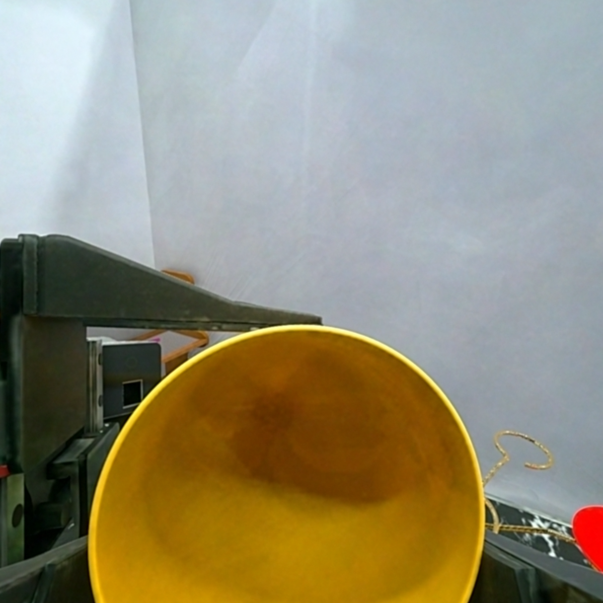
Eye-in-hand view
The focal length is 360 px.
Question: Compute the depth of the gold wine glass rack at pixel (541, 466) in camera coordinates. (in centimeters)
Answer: 31.7 cm.

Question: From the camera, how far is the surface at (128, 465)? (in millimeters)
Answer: 82 mm.

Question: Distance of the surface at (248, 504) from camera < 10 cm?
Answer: No.

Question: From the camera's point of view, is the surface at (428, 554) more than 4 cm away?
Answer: Yes.

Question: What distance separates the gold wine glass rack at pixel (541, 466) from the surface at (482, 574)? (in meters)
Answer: 0.305 m.

